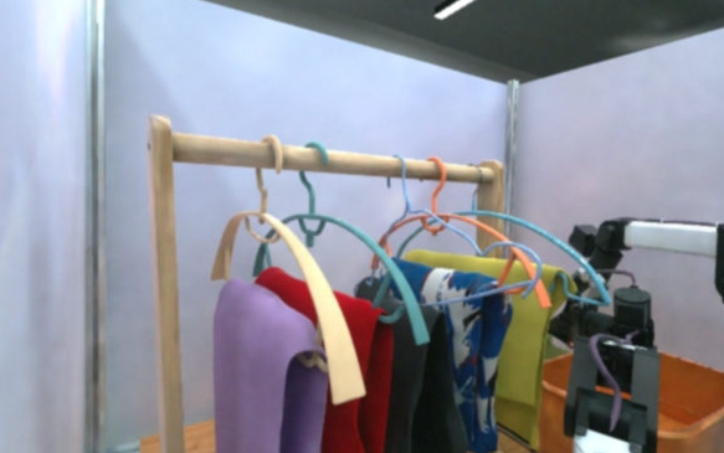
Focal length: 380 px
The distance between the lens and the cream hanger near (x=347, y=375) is 293 mm.
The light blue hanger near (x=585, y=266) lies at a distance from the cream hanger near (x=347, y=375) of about 367 mm.
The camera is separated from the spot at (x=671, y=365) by 839 mm.
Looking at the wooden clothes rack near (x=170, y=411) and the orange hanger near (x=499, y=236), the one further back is the orange hanger.
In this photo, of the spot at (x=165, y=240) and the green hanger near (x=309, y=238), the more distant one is the green hanger near (x=309, y=238).
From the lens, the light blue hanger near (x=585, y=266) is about 487 mm away.
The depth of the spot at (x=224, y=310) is 485 mm.
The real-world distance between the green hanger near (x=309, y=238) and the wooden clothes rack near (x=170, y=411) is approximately 220 mm.
